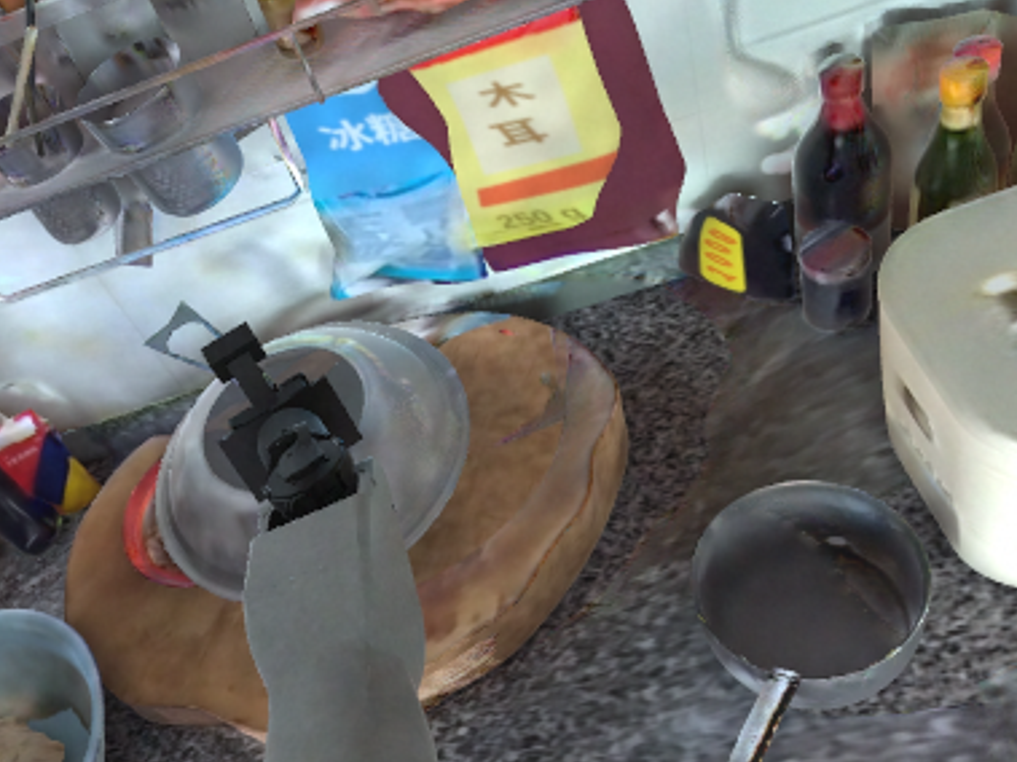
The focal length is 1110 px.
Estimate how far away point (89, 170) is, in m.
0.86
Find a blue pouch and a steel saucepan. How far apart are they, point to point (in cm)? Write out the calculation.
Blue pouch: pixel (366, 159), depth ≈ 96.3 cm
Steel saucepan: pixel (835, 607), depth ≈ 91.9 cm
Difference across the image ≈ 54.6 cm
Depth difference = 96.3 - 91.9 = 4.4 cm
Total distance = √(difference across the image² + depth difference²) = √(54.6² + 4.4²) = 54.8 cm
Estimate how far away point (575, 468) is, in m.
0.99
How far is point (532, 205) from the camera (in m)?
1.00
